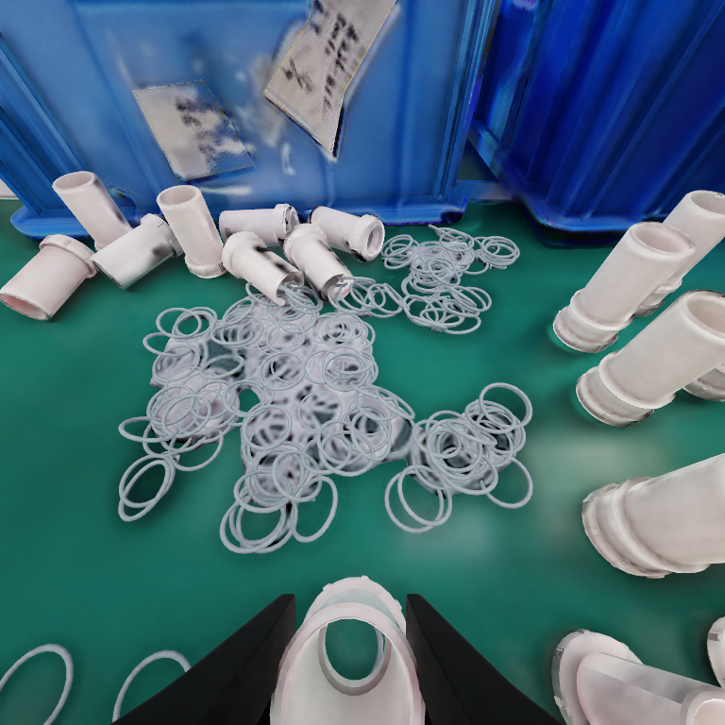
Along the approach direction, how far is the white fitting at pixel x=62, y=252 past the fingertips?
~129 mm

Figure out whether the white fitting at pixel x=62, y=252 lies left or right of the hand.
Left

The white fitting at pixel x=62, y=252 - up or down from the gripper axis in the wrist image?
Up

